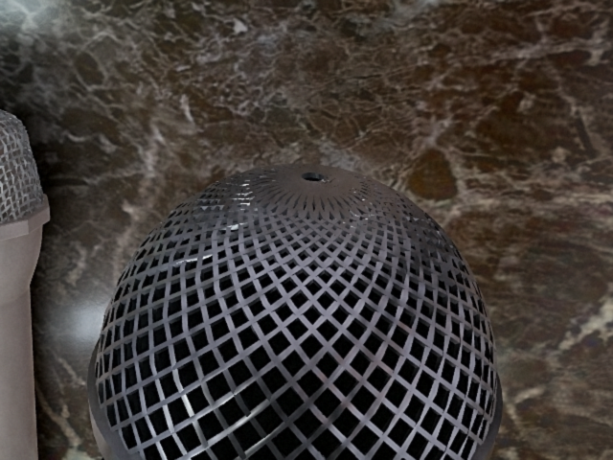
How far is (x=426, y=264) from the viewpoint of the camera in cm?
6.2

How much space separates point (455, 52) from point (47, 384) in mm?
193

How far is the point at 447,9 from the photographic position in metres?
0.184

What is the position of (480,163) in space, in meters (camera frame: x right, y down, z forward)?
(0.057, -0.022, 0.197)

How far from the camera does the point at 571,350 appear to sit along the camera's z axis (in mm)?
212

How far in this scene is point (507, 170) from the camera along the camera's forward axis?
197mm

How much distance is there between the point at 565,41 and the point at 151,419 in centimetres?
17.6

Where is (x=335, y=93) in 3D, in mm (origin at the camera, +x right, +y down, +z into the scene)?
(9, -44, 194)

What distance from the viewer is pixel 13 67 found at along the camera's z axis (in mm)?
199

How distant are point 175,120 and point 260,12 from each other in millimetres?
44

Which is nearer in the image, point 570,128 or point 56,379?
point 570,128

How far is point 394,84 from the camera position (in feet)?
0.629

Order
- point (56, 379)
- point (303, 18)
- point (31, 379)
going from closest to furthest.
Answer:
point (303, 18)
point (31, 379)
point (56, 379)

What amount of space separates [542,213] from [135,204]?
0.139 m

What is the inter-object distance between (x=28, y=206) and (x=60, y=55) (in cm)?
5.2

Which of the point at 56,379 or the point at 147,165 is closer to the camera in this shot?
the point at 147,165

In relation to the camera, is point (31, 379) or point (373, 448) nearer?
point (373, 448)

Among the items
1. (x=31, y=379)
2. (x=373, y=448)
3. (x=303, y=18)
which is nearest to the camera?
(x=373, y=448)

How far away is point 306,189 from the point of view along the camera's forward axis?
0.064m

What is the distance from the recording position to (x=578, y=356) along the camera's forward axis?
0.698 feet

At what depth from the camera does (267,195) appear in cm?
6.3

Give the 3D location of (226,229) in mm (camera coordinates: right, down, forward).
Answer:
(-8, 0, 60)

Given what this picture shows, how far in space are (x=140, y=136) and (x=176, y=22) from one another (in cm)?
3.9
